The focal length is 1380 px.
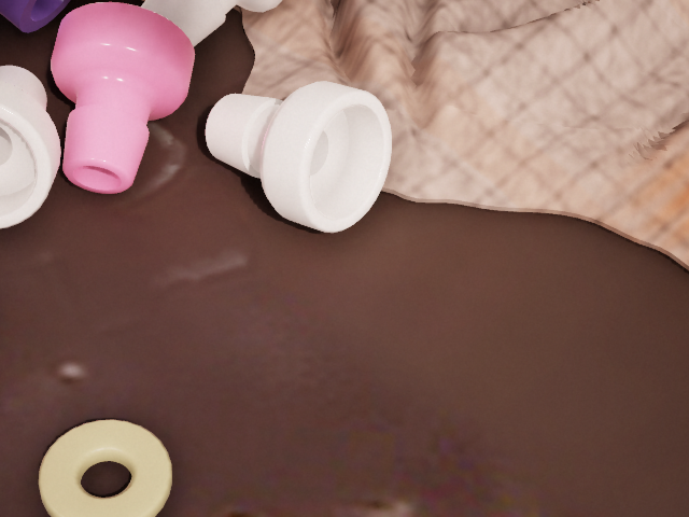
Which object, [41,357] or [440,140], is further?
[440,140]

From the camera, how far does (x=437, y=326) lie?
0.227m

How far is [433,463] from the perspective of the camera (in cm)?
20.9

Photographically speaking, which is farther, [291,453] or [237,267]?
[237,267]

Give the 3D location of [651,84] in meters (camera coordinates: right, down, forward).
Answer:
(0.057, -0.032, 0.257)

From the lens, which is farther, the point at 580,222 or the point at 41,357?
the point at 580,222

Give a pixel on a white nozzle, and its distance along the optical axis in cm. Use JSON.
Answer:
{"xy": [317, 180], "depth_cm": 23.8}

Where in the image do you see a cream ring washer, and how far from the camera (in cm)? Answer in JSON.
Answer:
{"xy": [58, 502], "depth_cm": 19.5}

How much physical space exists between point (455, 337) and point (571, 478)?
0.102 ft

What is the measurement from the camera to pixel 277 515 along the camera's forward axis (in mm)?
201

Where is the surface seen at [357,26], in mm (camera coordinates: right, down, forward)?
(3, -44, 261)

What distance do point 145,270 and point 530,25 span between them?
8.6 cm

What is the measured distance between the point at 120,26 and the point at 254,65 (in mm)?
37

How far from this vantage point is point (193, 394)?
214 millimetres

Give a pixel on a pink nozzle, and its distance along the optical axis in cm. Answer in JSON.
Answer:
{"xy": [127, 79], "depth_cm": 23.6}

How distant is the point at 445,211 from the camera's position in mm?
245

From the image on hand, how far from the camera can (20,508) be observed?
0.653 ft

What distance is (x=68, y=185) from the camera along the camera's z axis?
0.243 m

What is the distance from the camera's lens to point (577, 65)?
255 millimetres
